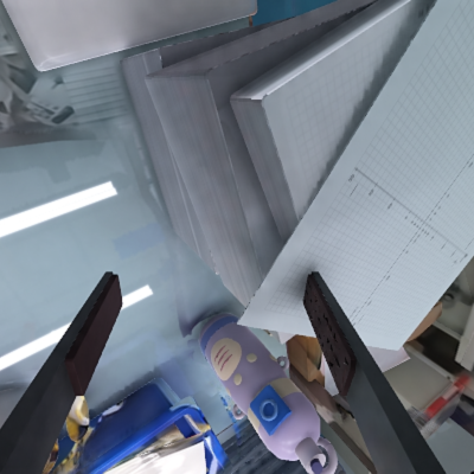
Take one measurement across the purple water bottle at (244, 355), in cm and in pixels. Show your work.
Real span: about 15.5 cm
Opposite edges: (224, 313), (279, 425)
Span in the image = sqrt((279 - 224)^2 + (425 - 313)^2) = 125 px
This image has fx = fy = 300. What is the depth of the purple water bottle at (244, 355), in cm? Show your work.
Depth = focal length * real span / span in the image = 300 * 15.5 / 125 = 37.2 cm
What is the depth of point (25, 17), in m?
0.213
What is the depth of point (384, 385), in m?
0.094
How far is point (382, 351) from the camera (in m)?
0.633
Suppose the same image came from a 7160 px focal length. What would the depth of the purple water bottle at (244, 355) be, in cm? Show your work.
Depth = focal length * real span / span in the image = 7160 * 15.5 / 125 = 887.8 cm
